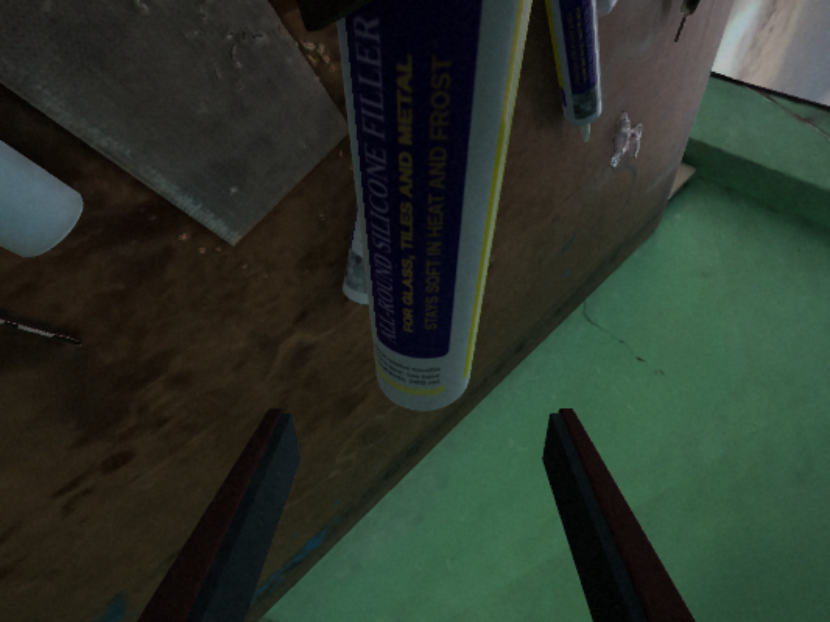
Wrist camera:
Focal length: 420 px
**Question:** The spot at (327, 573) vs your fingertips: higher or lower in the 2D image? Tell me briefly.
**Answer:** The spot at (327, 573) is lower in the 2D image.

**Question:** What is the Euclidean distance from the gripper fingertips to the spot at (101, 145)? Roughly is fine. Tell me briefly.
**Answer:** About 11 inches from the spot at (101, 145).

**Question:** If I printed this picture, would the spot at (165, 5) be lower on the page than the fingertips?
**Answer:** No.

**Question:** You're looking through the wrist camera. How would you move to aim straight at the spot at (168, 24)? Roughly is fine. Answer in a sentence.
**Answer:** Correction is 6 inches to the left and 5 inches up.

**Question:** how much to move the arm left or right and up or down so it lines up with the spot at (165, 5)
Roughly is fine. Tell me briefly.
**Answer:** Roughly 6 inches to the left and 6 inches up.

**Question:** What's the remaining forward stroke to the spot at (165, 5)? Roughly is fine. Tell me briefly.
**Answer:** The spot at (165, 5): 7 inches.

